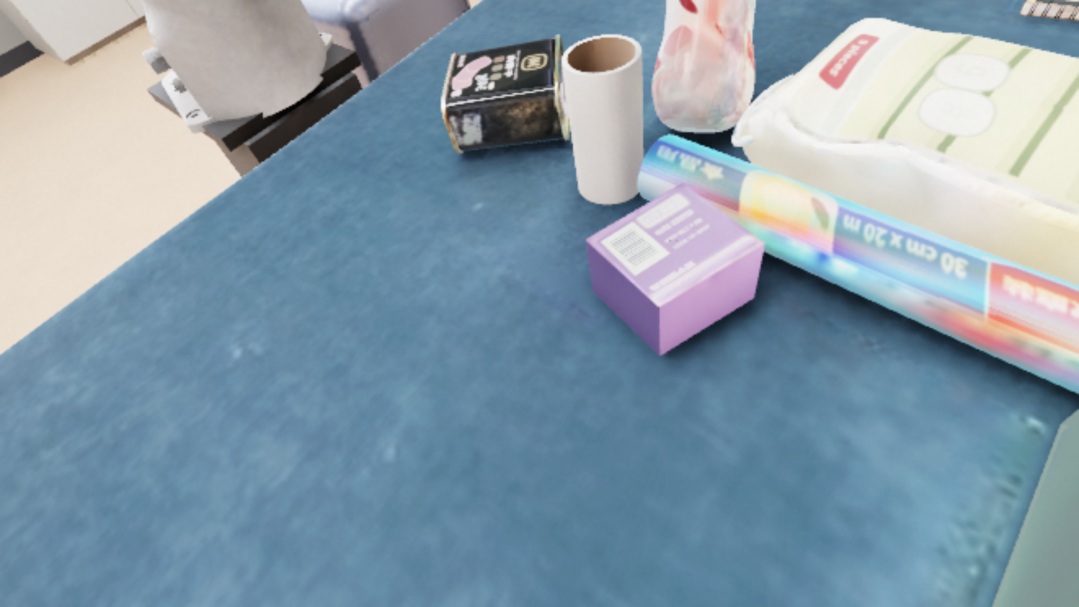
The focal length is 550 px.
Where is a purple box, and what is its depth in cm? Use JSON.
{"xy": [661, 268], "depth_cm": 28.9}
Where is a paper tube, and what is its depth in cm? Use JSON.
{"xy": [606, 128], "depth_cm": 34.2}
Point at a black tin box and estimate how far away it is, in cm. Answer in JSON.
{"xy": [482, 87], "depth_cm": 42.3}
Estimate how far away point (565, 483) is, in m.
0.280
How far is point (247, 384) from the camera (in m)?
0.361
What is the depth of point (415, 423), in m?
0.319
